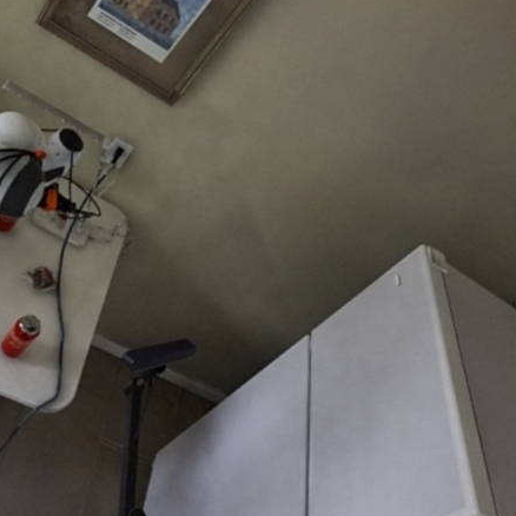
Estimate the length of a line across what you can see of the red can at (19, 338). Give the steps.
True size ~ 12.4 cm
Edge pixels: (7, 355), (36, 316)
Size in pixels = sqrt((36 - 7)**2 + (355 - 316)**2) = 49 px
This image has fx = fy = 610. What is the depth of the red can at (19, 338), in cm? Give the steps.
Distance from the camera = focal length * true size / size in pixels = 610 * 12.4 / 49 = 154.4 cm
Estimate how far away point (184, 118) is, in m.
1.966
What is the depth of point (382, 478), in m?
1.300
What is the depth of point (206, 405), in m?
2.800
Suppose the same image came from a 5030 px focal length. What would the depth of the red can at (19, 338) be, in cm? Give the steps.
Distance from the camera = focal length * true size / size in pixels = 5030 * 12.4 / 49 = 1272.9 cm
